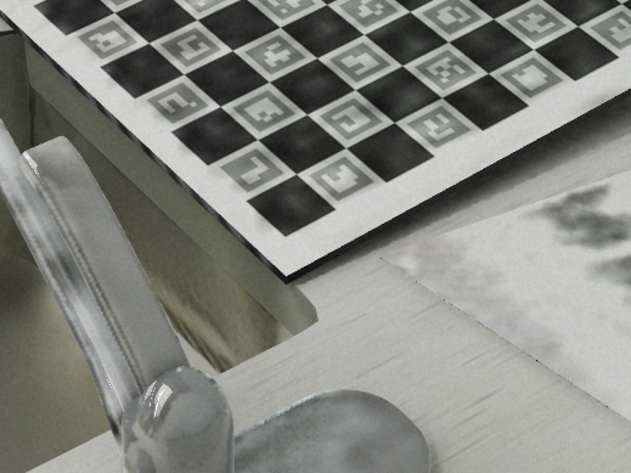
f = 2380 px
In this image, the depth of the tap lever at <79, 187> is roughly 90.4cm.
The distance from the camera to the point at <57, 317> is 125.7cm.
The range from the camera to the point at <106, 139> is 117.3cm.
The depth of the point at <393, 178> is 112.1cm.
